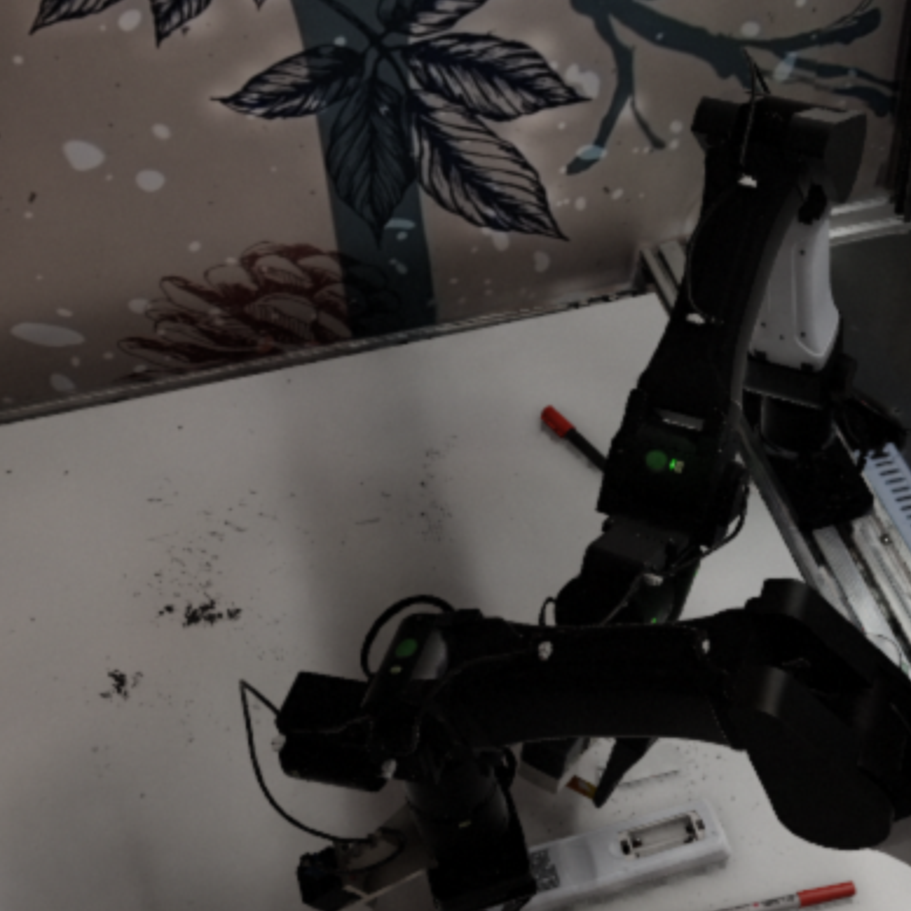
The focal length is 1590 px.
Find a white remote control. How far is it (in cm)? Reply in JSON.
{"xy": [647, 834], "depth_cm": 115.3}
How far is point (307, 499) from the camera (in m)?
1.393
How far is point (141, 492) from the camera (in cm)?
139.9
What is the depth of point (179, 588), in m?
1.326
